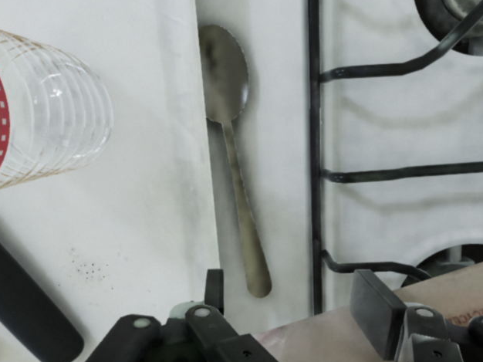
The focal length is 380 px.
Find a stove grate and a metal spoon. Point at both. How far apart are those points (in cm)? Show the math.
Stove grate: at (331, 264), depth ≈ 24.3 cm
Metal spoon: at (222, 80), depth ≈ 23.5 cm
Gap in the image plane ≈ 13.5 cm
Depth gap = 24.3 − 23.5 = 0.8 cm
Total distance = √(gap in the image plane² + depth gap²) = √(13.5² + 0.8²) = 13.5 cm
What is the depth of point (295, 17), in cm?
22.3
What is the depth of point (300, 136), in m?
0.242
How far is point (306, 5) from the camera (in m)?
0.222
